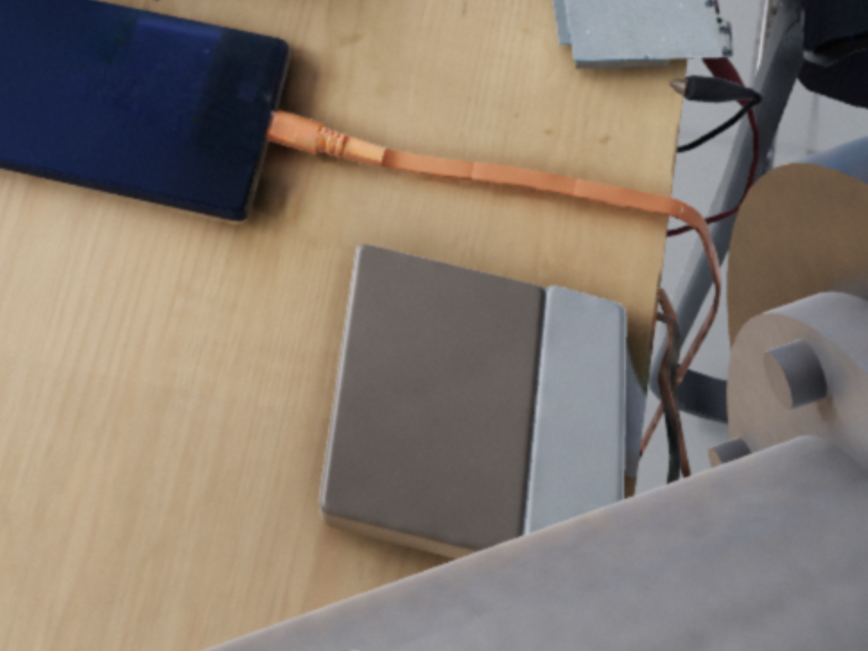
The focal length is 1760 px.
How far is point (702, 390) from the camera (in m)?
1.340
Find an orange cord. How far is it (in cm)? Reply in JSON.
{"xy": [309, 138], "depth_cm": 64.3}
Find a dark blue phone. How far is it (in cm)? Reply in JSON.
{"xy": [38, 63], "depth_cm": 66.2}
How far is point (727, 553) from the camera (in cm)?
22.1
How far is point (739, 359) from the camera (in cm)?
26.8
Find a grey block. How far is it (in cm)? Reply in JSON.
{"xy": [443, 451], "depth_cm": 57.8}
